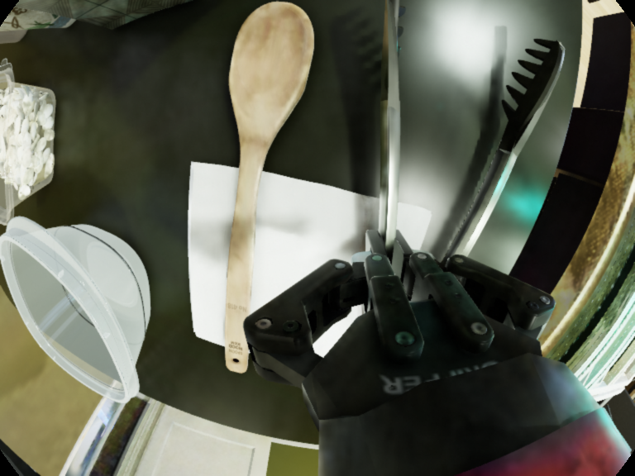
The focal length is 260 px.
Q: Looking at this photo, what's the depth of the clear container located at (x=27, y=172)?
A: 12.2 centimeters
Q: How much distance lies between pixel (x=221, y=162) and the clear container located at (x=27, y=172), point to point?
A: 19.2 centimeters
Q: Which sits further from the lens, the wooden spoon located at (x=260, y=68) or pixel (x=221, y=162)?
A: Pixel (x=221, y=162)
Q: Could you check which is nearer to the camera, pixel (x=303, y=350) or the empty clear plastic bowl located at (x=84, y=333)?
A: Pixel (x=303, y=350)
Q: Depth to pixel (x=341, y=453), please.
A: 4.1 centimeters
